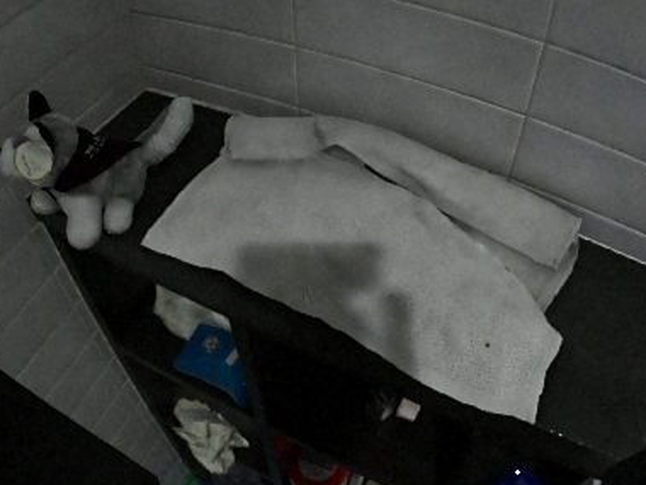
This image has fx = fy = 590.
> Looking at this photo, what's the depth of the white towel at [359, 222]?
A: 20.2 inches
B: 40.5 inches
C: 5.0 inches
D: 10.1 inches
A: 20.2 inches
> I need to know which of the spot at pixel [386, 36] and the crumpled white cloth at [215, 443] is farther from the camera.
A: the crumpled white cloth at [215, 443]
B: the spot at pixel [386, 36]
A: the crumpled white cloth at [215, 443]
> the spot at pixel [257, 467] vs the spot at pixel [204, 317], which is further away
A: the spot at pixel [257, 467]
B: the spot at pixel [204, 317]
A: the spot at pixel [257, 467]
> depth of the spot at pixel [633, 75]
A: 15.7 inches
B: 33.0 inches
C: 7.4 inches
A: 15.7 inches
